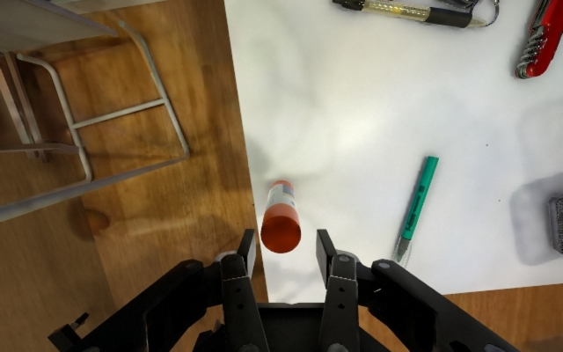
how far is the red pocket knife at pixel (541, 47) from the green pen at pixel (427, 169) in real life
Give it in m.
0.140
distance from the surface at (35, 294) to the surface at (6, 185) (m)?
0.560
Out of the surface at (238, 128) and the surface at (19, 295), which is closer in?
surface at (238, 128)
